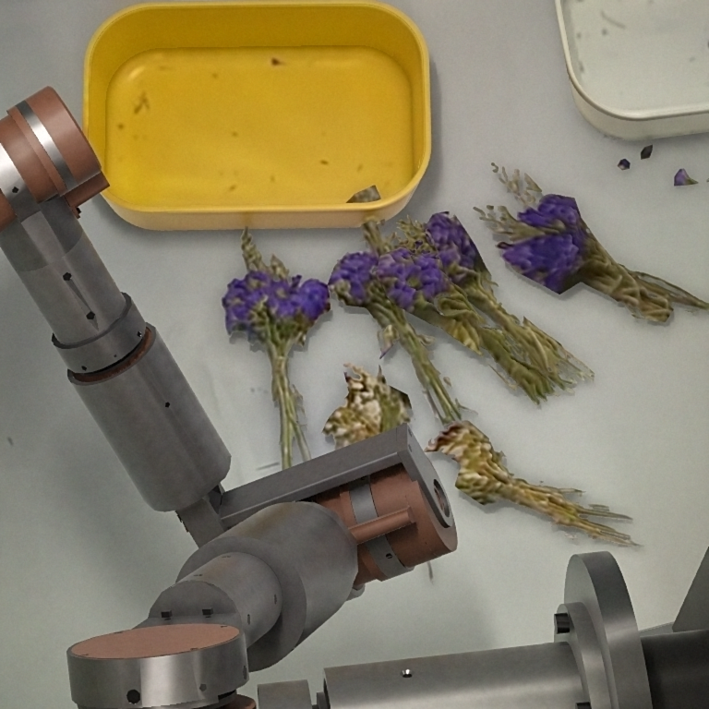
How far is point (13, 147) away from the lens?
56.96 inches

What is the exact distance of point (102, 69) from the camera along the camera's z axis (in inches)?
74.67

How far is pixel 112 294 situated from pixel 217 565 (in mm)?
215

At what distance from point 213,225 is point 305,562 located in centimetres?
50.1

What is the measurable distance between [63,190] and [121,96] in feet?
1.52

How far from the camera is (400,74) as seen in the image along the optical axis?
1.92 metres

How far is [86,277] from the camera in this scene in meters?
1.49

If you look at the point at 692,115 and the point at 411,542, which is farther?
the point at 692,115

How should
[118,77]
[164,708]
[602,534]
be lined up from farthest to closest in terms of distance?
[118,77] > [602,534] > [164,708]

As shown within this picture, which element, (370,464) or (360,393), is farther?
(360,393)

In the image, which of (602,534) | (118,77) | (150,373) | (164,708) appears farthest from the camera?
(118,77)

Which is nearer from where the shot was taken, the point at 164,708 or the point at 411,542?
the point at 164,708

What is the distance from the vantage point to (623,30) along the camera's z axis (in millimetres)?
1935

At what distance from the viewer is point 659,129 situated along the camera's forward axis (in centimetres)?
187.9

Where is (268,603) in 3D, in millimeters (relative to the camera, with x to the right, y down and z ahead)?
(-44, 128, 1366)

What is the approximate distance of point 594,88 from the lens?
191.9 centimetres

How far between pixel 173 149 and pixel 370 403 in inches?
9.86

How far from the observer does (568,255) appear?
1838 millimetres

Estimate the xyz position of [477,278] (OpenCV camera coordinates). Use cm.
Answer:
(8.6, -5.3, 185.0)

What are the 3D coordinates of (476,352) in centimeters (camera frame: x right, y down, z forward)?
(8.4, -0.2, 183.2)

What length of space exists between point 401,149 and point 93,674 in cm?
75.9

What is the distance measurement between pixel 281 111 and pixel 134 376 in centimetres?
44.9

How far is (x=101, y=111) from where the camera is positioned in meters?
1.89
